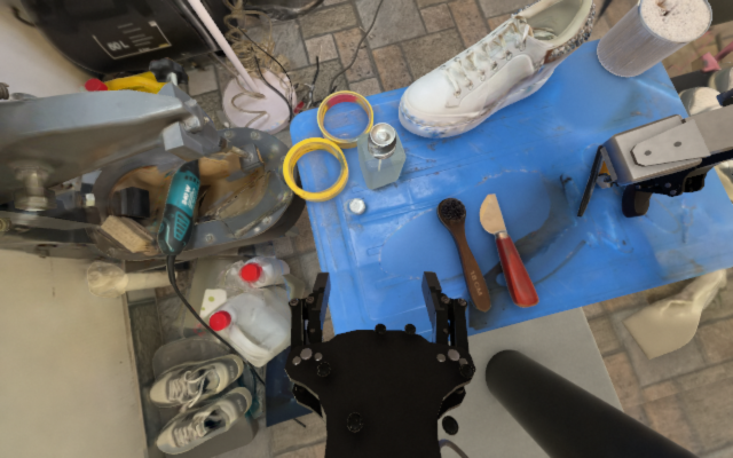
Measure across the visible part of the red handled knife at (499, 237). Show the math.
Actual size ~ 16.7 cm
Edge pixels: (484, 199), (528, 306)
Size in pixels = sqrt((528 - 484)**2 + (306 - 199)**2) = 116 px
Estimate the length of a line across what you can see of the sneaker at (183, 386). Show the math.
Actual size ~ 28.5 cm
Edge pixels: (150, 394), (241, 373)
Size in pixels = sqrt((241 - 150)**2 + (394 - 373)**2) = 93 px
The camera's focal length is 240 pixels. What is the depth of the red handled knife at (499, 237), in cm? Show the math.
Distance from the camera = focal length * actual size / size in pixels = 240 * 16.7 / 116 = 34.6 cm
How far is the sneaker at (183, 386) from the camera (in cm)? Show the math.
Distance from the camera = focal length * actual size / size in pixels = 240 * 28.5 / 93 = 73.5 cm
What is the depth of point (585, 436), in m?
0.332
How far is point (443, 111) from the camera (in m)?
0.358
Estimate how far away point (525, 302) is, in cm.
33.5
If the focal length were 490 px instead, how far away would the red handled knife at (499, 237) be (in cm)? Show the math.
Distance from the camera = focal length * actual size / size in pixels = 490 * 16.7 / 116 = 70.5 cm
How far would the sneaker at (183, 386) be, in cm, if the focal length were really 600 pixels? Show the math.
Distance from the camera = focal length * actual size / size in pixels = 600 * 28.5 / 93 = 183.9 cm
